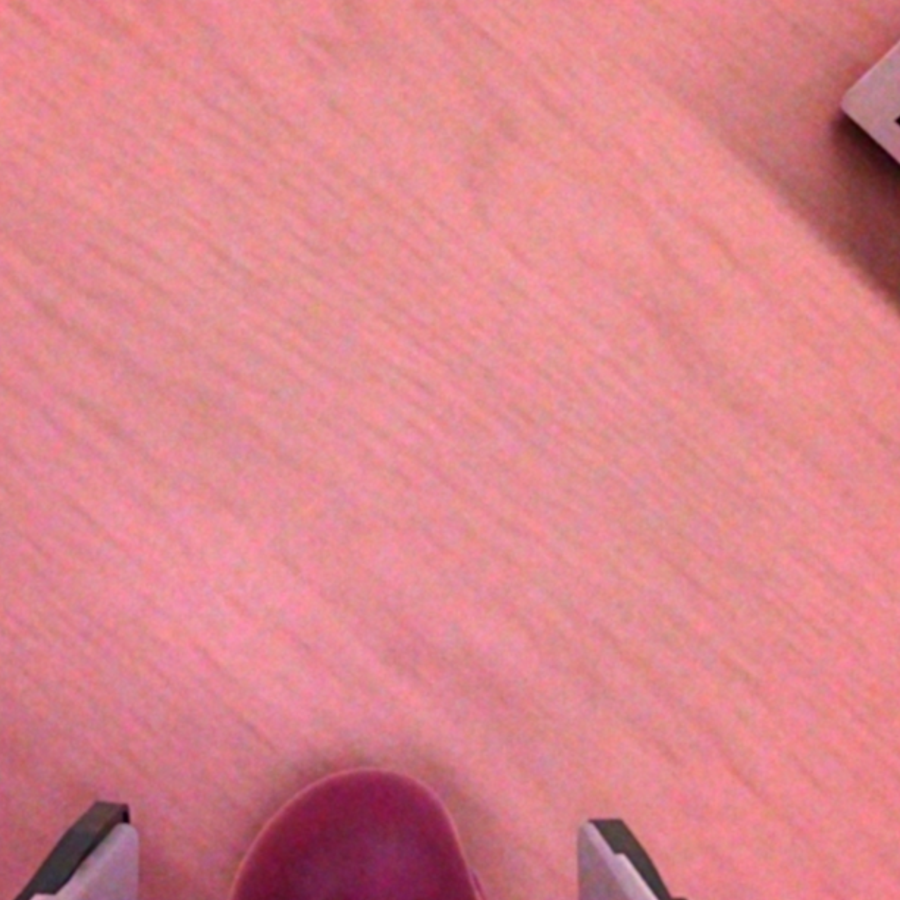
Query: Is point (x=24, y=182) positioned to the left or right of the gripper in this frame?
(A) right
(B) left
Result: (B) left
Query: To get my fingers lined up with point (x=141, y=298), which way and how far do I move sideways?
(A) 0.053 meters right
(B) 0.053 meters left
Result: (B) 0.053 meters left
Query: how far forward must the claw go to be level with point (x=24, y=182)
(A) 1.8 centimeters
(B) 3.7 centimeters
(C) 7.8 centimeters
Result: (B) 3.7 centimeters
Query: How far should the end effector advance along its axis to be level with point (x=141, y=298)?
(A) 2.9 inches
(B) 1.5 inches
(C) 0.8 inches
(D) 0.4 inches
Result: (B) 1.5 inches
